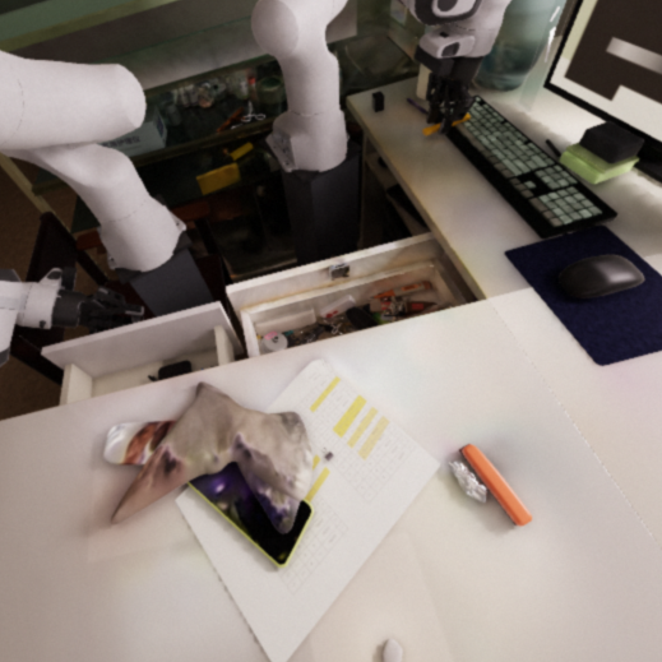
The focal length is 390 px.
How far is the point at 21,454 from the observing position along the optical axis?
0.58m

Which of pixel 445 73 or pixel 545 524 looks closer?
pixel 545 524

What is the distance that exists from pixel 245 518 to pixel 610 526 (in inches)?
16.40

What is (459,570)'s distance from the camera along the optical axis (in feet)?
1.80

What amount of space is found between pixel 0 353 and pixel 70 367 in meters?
0.21

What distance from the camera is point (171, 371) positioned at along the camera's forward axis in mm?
839

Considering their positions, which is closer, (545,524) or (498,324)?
(545,524)

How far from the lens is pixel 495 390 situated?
636mm

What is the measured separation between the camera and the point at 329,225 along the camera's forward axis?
1.01 m

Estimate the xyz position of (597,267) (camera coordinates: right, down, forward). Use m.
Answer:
(0.377, -0.122, 0.680)

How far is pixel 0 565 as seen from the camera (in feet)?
1.70

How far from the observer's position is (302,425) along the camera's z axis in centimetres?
59.6

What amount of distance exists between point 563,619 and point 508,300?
0.39 m

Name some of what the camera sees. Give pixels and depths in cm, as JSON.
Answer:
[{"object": "white desk drawer", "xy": [313, 285], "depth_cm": 82.7}, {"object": "keyboard", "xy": [537, 197], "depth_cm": 78.2}, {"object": "crumpled grey cloth", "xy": [241, 430], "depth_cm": 56.5}, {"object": "white paper", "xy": [342, 491], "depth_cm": 57.4}]

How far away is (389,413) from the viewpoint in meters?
0.62

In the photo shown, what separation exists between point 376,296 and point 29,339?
779 mm

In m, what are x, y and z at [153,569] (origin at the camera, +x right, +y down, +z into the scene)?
(-0.243, 0.289, 0.529)
